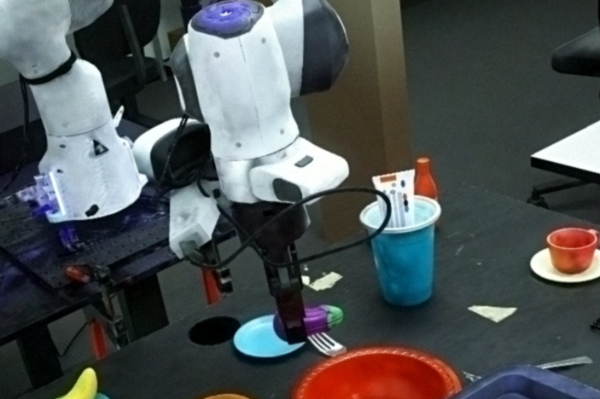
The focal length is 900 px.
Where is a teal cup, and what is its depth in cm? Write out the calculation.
Location: (407, 280)
Opposite edges: (372, 246), (433, 253)
Apparent size = √((433 - 372)² + (253 - 246)²) = 61 px
Physical size ≈ 7.8 cm
Depth = focal length · physical size / apparent size = 900 · 7.8 / 61 = 115.1 cm
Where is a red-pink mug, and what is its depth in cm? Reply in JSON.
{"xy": [577, 255], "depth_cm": 113.9}
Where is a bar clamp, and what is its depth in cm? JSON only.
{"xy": [117, 327], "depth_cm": 136.0}
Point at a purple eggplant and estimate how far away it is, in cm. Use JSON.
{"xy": [325, 313], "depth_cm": 98.3}
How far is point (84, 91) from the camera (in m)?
1.39
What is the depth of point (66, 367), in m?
2.64
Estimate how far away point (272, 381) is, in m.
1.09
